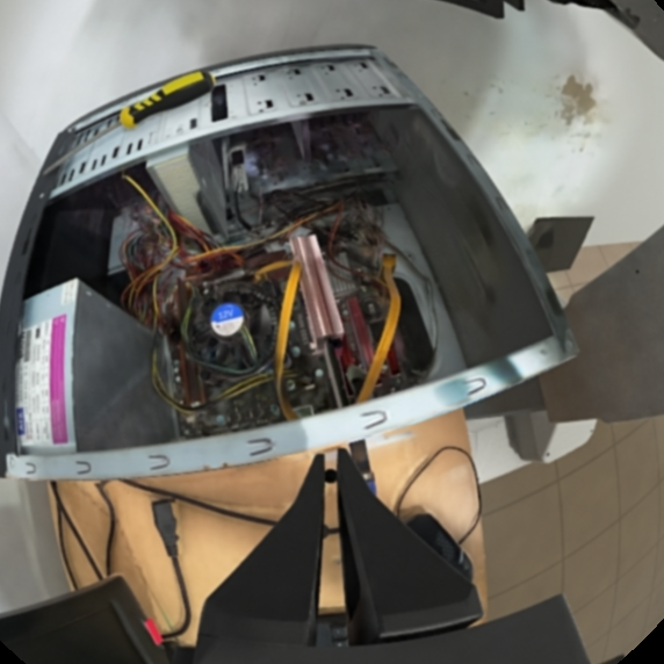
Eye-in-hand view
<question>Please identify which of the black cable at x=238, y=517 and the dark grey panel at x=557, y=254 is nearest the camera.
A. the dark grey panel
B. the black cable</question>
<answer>B</answer>
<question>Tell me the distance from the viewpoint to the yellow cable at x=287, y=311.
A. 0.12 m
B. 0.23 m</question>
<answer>B</answer>
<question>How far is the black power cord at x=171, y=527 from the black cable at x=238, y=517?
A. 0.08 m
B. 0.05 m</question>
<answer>A</answer>
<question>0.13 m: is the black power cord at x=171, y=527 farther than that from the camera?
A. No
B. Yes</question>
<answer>B</answer>
